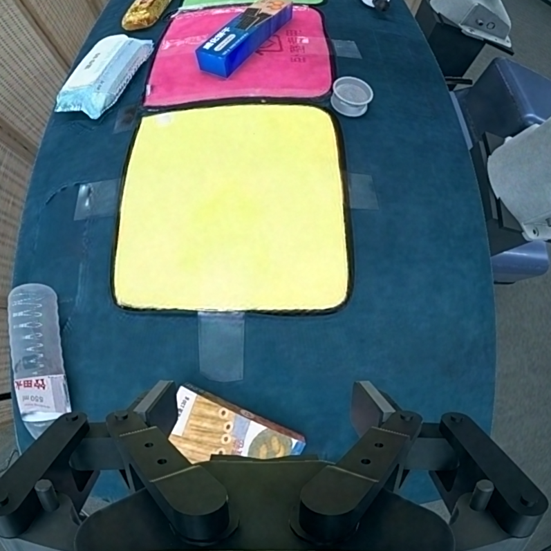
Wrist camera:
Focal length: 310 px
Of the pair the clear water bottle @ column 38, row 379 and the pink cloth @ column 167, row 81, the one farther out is the pink cloth.
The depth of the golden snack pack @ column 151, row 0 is 41.0 centimetres.
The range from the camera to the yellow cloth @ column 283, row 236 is 36.1 centimetres.
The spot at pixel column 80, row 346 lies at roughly 33.7 centimetres from the camera.
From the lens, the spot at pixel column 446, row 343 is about 34.2 centimetres away.
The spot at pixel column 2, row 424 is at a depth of 75.3 centimetres.
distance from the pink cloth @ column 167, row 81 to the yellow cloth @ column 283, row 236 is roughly 32.4 centimetres
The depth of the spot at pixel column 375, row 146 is 39.0 centimetres.
